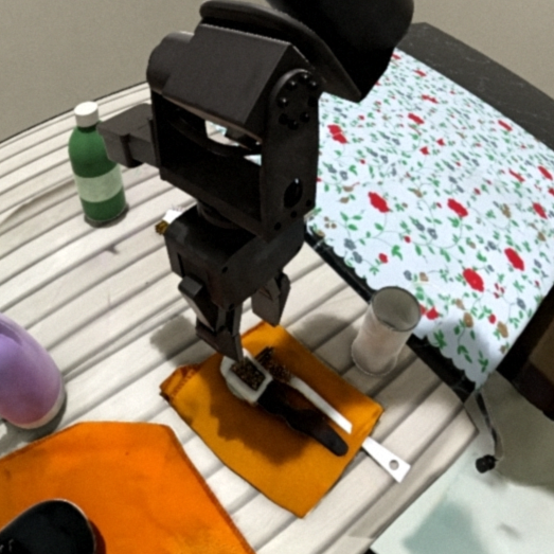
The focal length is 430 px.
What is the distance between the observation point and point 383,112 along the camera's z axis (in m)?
0.802

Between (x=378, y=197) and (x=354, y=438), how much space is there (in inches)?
14.82

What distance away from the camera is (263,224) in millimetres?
219

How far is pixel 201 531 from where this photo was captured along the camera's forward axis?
34.9cm

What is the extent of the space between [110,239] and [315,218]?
28.0 cm

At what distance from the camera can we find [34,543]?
0.271 metres

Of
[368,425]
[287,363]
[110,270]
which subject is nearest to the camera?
[368,425]

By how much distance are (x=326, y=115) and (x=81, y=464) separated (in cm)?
68.4

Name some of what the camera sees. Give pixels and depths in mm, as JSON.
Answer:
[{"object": "purple spray bottle", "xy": [31, 387], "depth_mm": 344}, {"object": "dark handled shoe brush", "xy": [244, 378], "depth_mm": 422}]

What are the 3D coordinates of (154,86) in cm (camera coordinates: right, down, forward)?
(-6.9, -10.3, 21.4)

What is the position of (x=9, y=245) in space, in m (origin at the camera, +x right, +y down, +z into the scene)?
(-0.369, -0.043, 0.516)

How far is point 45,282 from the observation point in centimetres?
49.0

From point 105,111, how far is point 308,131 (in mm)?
647

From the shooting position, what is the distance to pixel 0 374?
0.311m

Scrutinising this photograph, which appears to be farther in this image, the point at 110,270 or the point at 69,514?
the point at 110,270

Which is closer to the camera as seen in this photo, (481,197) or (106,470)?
(106,470)

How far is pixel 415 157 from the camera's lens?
72.2 centimetres

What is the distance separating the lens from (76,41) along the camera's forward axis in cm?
135.4
